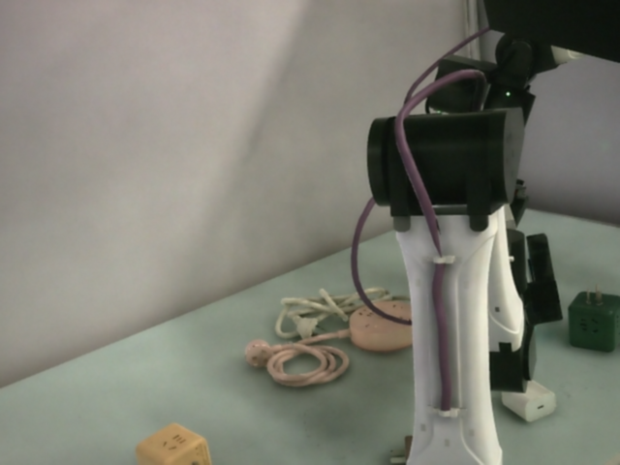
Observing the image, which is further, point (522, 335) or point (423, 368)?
point (522, 335)

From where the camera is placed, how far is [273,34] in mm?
1296

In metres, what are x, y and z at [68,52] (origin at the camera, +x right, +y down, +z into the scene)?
(-0.345, -0.256, 1.100)

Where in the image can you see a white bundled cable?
[342, 301]

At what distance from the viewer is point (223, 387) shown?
3.369ft

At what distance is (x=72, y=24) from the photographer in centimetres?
109.6

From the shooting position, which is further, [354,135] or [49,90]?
[354,135]

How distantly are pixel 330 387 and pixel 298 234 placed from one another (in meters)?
0.463

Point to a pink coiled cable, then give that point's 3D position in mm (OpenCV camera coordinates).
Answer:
[261,356], at (-67, 170, 1053)

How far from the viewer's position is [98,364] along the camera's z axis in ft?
3.740

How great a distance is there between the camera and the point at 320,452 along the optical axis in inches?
33.81

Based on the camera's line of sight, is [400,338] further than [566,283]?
No

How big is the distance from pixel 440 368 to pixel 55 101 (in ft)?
2.600

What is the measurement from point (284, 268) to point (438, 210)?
87.6 centimetres

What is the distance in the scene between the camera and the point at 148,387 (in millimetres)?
1053

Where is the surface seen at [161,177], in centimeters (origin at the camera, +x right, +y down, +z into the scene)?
(-23.6, -8.7, 122.2)

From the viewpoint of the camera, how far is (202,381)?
104.9cm

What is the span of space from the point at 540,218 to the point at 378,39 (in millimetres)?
455

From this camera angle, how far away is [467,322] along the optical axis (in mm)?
512

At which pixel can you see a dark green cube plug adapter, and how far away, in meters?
(590, 313), 0.963 meters
